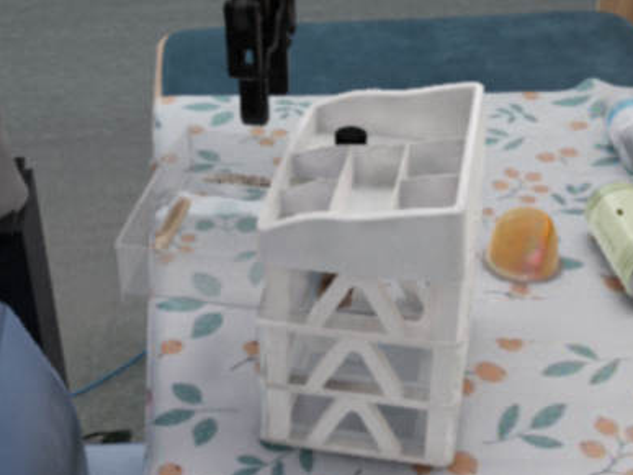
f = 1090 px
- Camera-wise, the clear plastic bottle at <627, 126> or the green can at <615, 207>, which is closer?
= green can
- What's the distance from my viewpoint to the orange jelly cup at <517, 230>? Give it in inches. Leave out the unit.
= 43.3
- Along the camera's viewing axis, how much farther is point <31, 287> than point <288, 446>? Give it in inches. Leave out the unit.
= 12.9
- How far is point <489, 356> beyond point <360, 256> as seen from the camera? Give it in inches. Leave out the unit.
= 8.7
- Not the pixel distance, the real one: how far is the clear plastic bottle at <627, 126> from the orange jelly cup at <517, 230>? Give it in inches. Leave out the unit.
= 11.1
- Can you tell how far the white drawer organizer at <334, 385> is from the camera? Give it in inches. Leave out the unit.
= 34.4
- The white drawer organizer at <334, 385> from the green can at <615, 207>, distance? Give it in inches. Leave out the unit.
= 16.1
